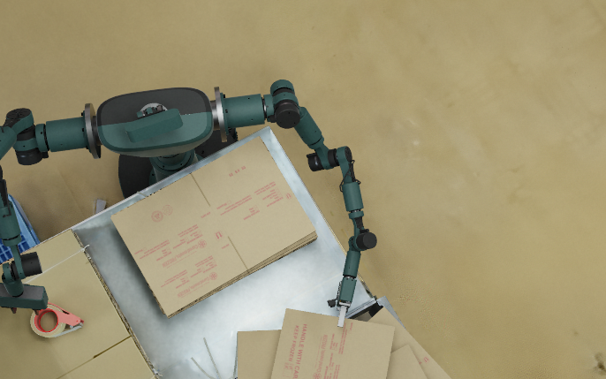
closest between the spot at pixel 344,290 and the spot at pixel 532,3: the spot at pixel 344,290
less depth (the spot at pixel 361,10 vs the flat brown cardboard box at 352,365): the flat brown cardboard box at 352,365
the spot at pixel 249,142 z distance from camera: 3.44 meters
camera range to the flat carton at 253,367: 3.41 meters
